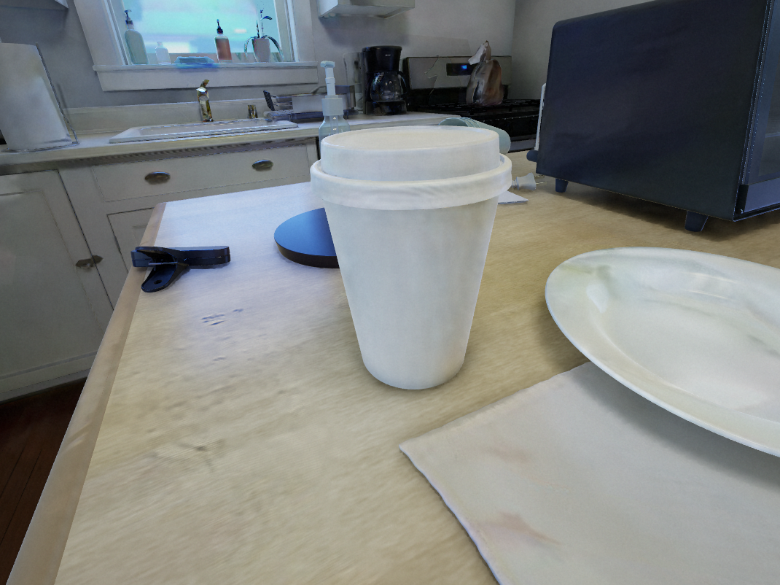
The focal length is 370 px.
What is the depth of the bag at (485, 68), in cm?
167.1
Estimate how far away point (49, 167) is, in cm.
114.2
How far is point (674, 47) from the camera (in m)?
0.328
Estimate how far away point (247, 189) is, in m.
1.415
